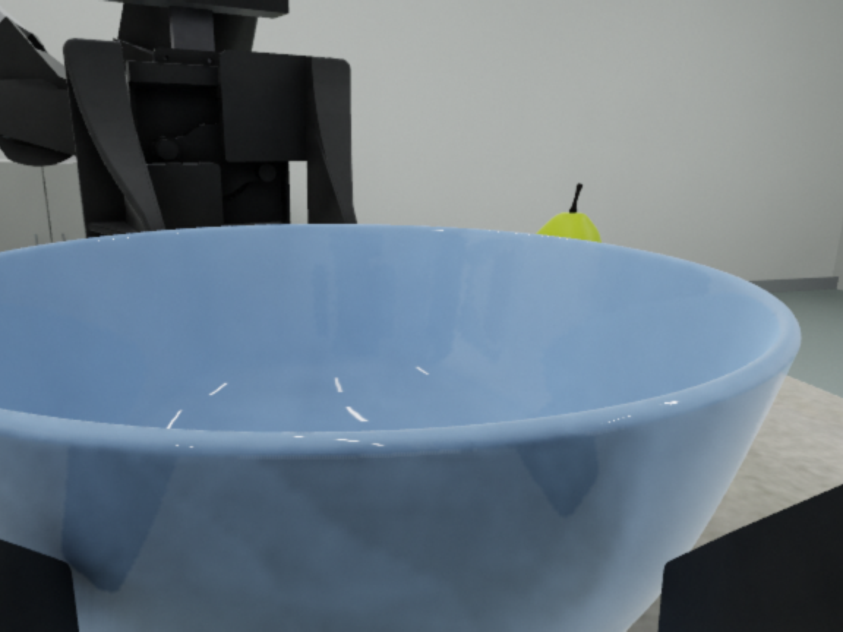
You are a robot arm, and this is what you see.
### How far back from the lens is pixel (808, 465) in inches? Roughly is fine.
10 inches

### the depth at pixel (47, 78) in inches? Roughly is fine.
13 inches

### Camera view: pixel (808, 465) left or right of the gripper?
Right

### Is pixel (47, 78) right of the gripper or left of it?
Left

